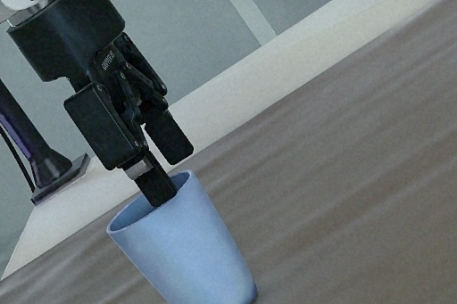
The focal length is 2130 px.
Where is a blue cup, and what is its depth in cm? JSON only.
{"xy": [187, 252], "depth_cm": 156.7}
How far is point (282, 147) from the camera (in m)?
1.96
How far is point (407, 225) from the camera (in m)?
1.54
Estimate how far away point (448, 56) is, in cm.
187.5
